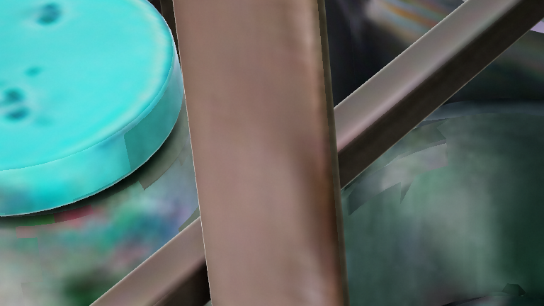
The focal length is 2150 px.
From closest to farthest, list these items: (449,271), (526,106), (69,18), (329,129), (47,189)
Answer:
(329,129)
(47,189)
(69,18)
(526,106)
(449,271)

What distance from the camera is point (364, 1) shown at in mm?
567

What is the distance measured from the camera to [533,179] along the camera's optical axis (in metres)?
0.572

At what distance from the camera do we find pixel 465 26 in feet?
0.974

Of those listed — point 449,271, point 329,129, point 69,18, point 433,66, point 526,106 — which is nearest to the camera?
point 329,129

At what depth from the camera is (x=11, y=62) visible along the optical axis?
0.441 m

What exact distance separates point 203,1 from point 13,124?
197mm

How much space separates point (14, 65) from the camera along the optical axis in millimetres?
440

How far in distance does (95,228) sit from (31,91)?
3.1 centimetres

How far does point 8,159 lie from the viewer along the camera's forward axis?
417 mm

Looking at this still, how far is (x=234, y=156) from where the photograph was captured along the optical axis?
243 mm

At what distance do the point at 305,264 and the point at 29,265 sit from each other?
0.191 meters

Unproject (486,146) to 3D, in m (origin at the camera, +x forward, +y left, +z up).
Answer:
(0.566, -0.057, 0.002)

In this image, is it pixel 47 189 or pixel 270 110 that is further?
pixel 47 189

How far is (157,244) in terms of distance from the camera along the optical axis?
0.436 metres

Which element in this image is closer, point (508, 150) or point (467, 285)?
point (508, 150)

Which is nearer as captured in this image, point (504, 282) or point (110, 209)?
point (110, 209)

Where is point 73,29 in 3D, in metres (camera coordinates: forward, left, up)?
(0.448, 0.041, 0.026)

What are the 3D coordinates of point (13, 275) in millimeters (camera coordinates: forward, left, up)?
(429, 52, -24)

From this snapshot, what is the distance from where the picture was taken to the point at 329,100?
0.231 m

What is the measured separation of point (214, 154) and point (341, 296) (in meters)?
0.022

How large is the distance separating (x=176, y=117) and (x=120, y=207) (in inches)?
0.92
